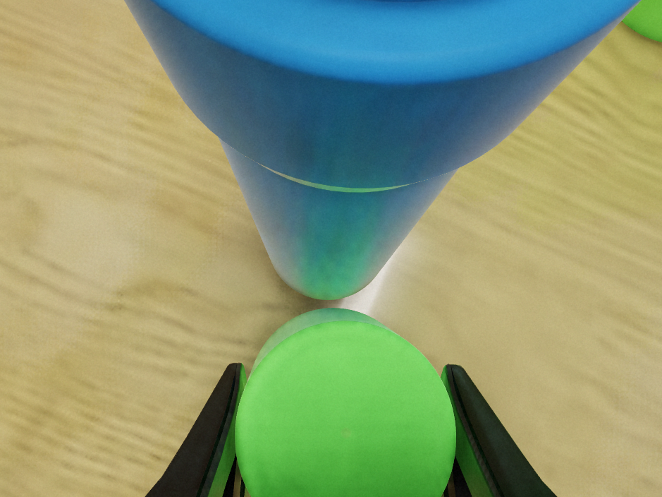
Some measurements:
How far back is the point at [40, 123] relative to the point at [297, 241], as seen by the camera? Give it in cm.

9.5

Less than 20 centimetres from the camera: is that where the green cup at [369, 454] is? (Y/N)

Y

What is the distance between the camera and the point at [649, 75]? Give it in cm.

20.8

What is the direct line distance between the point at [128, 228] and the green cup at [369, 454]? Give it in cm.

13.4

